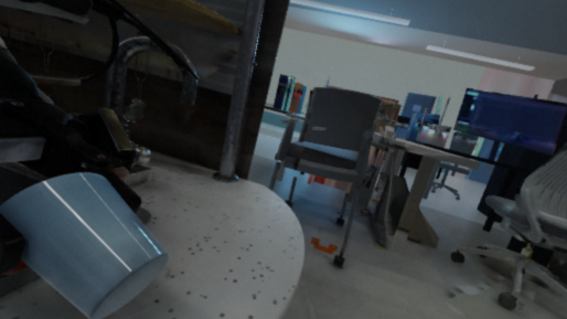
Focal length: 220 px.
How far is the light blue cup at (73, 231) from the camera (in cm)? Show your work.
Actual size: about 7.5 cm
Endpoints: (34, 184), (130, 300)
Apparent size = sqrt((130 - 34)^2 + (300 - 184)^2) = 151 px
Distance from the camera = focal length * actual size / apparent size = 220 * 7.5 / 151 = 10.9 cm
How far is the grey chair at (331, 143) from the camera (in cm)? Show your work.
Actual size: about 41.0 cm
Endpoints: (323, 177), (345, 89)
Apparent size = sqrt((345 - 323)^2 + (177 - 89)^2) = 91 px
Distance from the camera = focal length * actual size / apparent size = 220 * 41.0 / 91 = 99.1 cm
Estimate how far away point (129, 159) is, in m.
0.174
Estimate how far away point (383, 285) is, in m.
1.081
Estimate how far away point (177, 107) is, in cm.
41.8
